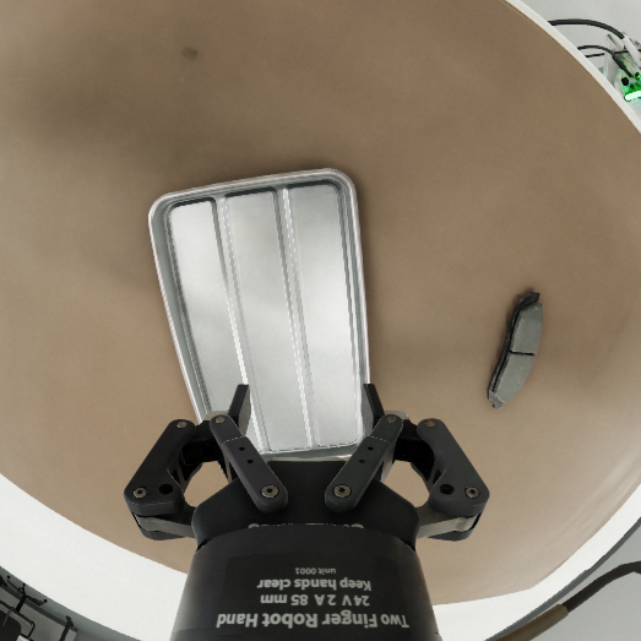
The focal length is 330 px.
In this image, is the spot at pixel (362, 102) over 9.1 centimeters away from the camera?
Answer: Yes
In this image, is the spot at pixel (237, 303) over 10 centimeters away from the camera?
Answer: Yes
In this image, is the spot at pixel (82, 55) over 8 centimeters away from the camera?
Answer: Yes
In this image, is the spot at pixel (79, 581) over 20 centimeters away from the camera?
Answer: Yes
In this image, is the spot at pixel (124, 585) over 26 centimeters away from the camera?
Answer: Yes
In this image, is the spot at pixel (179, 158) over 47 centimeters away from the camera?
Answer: No
